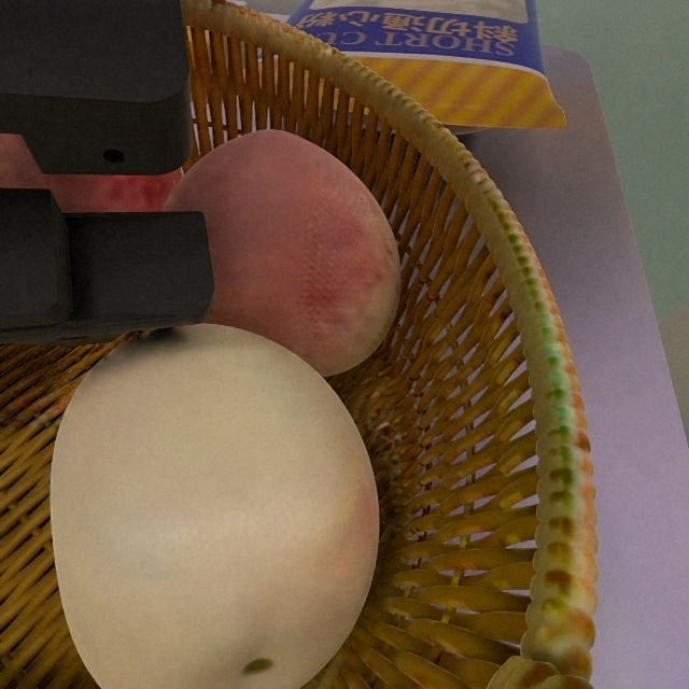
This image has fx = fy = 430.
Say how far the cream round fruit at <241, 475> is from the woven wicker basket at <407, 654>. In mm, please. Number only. 52
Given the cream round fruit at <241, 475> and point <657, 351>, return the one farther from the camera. point <657, 351>
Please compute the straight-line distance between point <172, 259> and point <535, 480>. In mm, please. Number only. 70
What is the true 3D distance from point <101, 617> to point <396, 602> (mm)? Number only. 67
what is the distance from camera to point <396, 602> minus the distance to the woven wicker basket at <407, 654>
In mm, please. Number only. 21
